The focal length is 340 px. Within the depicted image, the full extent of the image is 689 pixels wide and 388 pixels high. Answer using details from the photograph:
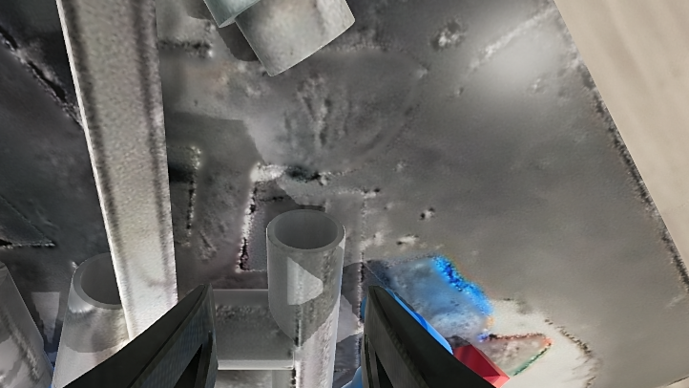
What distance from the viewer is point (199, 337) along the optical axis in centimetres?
7.6

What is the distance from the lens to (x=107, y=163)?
6.9 centimetres

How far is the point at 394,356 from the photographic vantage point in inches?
2.64

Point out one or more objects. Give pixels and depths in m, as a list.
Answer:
- saw (106, 50): 0.057 m
- grey tee (303, 290): 0.100 m

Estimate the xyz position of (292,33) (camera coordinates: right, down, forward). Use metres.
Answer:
(-0.011, -0.031, 0.066)

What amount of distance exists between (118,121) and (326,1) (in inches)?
1.94

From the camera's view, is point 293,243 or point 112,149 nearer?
point 112,149

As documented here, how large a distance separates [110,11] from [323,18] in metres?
0.04

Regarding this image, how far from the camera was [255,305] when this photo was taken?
4.45 inches

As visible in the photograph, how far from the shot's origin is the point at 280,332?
110 mm

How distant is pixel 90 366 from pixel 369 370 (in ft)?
0.31

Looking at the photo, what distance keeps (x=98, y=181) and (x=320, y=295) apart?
0.217 ft

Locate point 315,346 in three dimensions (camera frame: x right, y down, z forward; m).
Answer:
(-0.010, 0.049, 0.112)

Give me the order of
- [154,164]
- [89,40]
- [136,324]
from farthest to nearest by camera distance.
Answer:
[136,324] > [154,164] > [89,40]

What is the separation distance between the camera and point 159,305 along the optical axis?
10.7 centimetres

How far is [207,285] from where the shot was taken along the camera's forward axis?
8.8 centimetres

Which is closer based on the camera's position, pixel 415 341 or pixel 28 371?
pixel 415 341

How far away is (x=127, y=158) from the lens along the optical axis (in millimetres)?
72
